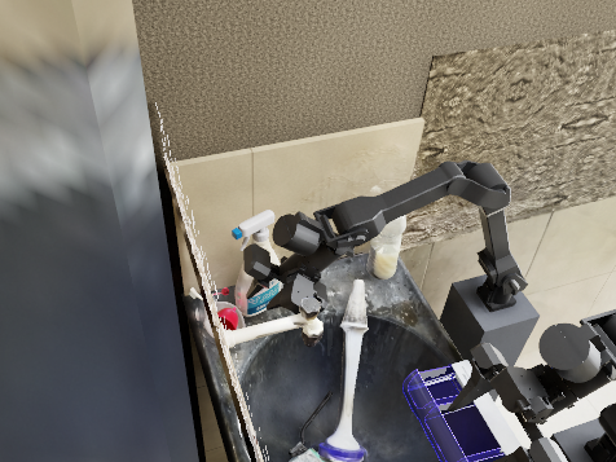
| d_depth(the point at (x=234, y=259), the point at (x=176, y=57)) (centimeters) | 34.0 |
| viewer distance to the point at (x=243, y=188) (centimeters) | 117.7 |
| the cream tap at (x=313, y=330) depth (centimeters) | 96.2 |
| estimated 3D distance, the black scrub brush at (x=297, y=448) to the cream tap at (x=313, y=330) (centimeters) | 42.0 |
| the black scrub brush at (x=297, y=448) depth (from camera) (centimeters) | 126.8 |
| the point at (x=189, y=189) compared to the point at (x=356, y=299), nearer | point at (x=189, y=189) |
